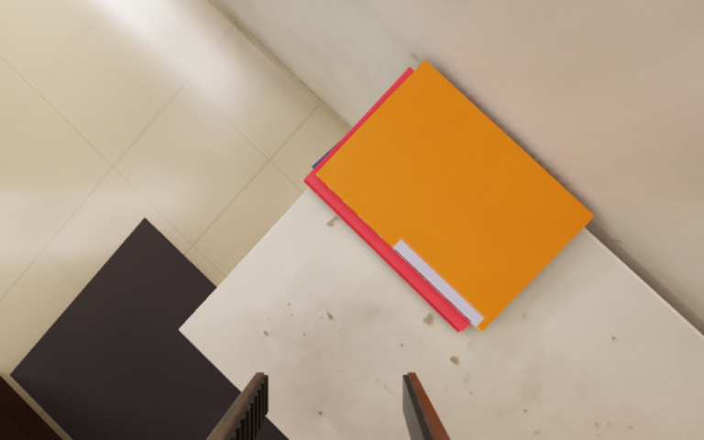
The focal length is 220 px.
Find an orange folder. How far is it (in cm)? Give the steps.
Pixel: (449, 162)
Endpoints: (370, 115), (537, 274)
Size in the image = sqrt((537 - 370)^2 + (274 - 115)^2) = 231 px
Real size: about 35.0 cm
Depth = focal length * real size / size in the image = 220 * 35.0 / 231 = 33.3 cm
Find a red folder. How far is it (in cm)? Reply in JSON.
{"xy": [357, 227], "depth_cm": 35.2}
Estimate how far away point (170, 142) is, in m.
1.144
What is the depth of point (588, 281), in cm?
34.9
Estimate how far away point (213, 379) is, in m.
1.150
